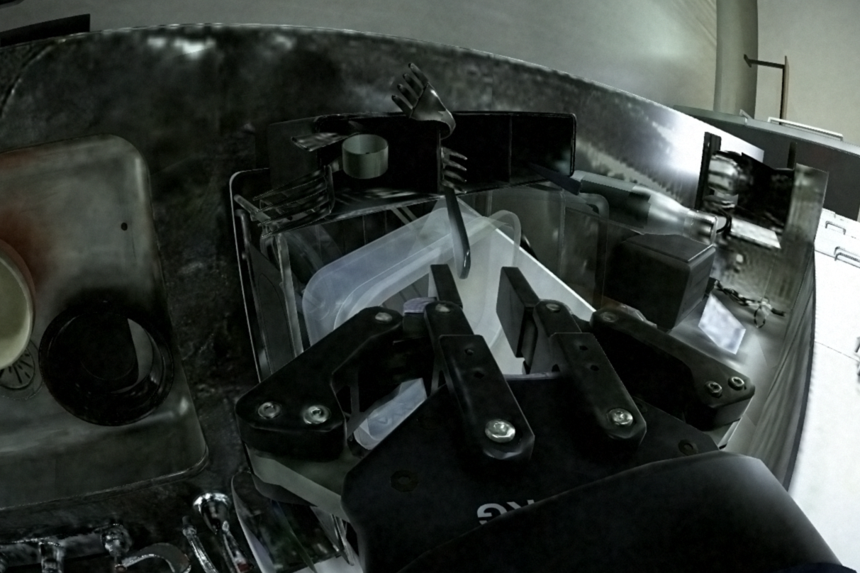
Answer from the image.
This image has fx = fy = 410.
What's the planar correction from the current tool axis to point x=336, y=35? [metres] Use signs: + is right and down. [-0.089, -0.148]
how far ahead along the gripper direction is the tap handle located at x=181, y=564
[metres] 0.025
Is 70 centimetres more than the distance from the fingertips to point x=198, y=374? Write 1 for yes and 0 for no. 1
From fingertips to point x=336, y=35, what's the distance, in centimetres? 30.8
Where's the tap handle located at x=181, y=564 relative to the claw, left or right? left
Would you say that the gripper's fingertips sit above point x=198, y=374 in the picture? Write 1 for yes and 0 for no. 1
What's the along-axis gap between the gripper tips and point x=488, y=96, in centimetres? 37.0
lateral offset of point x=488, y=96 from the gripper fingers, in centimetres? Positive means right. 8.4
